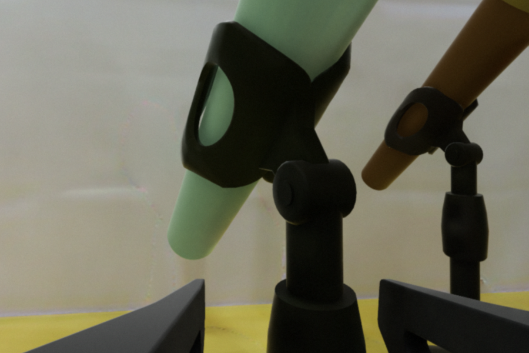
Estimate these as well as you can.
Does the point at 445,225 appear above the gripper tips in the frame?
Yes
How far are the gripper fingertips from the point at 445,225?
0.165m
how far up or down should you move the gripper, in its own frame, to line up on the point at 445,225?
0.023m down
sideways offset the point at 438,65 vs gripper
0.111m to the right
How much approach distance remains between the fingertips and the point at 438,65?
0.129m
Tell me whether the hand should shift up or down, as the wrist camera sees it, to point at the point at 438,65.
Up
